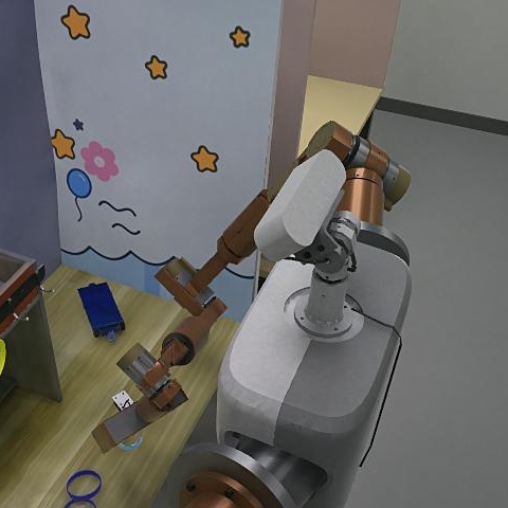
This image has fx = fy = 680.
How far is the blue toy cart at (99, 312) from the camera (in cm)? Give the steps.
Physical size ≈ 7.5 cm
Edge pixels: (88, 317), (117, 306)
Apparent size = √((117 − 88)² + (317 − 306)²) = 31 px
Distance from the camera = focal length × physical size ÷ apparent size = 680 × 7.5 ÷ 31 = 164.5 cm
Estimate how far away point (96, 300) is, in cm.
164.0
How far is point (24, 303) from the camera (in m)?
1.219
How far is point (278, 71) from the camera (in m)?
1.464
